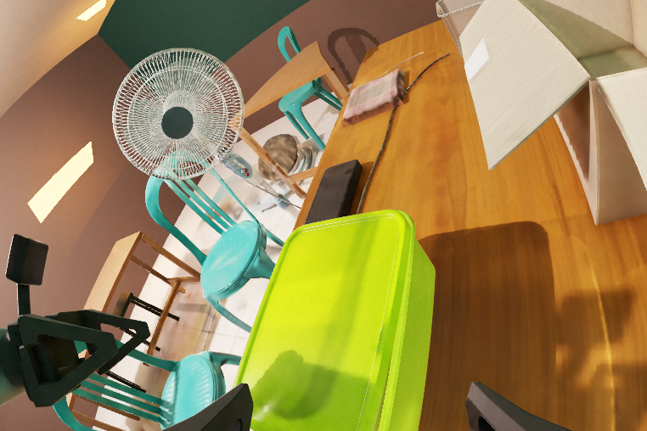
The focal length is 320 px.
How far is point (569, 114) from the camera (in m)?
0.27
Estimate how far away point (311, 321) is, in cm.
27.7
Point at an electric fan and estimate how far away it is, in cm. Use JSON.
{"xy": [175, 118], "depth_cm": 78.4}
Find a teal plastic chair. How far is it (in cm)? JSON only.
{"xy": [199, 372], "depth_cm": 96.4}
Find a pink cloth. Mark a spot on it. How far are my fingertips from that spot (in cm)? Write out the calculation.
Where the fingertips would meet: at (360, 399), depth ≈ 11.0 cm
Pink cloth: at (363, 103), depth ≈ 70.0 cm
Forward = object depth − fingertip depth = 70.0 − 11.0 = 59.0 cm
Right of the fingertips ≈ 2.0 cm
Down from the fingertips ≈ -33.6 cm
Total distance = √(forward² + right² + down²) = √(59.0² + 2.0² + (-33.6)²) = 67.9 cm
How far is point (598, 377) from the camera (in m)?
0.19
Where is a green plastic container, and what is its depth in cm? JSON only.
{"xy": [420, 274], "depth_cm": 31.0}
